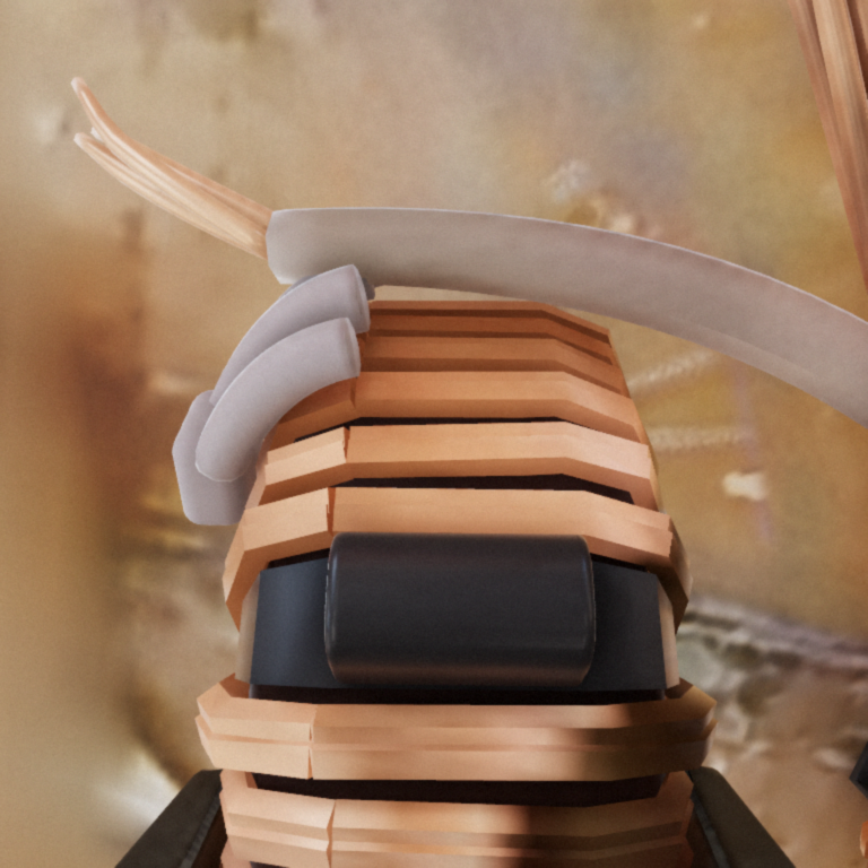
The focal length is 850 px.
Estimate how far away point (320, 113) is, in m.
0.215
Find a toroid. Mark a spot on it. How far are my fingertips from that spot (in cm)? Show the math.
Where the fingertips would meet: pixel (454, 800), depth ≈ 9.6 cm
Toroid: pixel (404, 508), depth ≈ 7.5 cm
Forward = object depth - fingertip depth = 7.5 - 9.6 = -2.1 cm
Right of the fingertips ≈ -0.5 cm
Down from the fingertips ≈ -3.5 cm
Straight-line distance = √(forward² + right² + down²) = √((-2.1)² + (-0.5)² + (-3.5)²) = 4.1 cm
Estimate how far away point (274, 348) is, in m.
0.082
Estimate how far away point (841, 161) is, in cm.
8.6
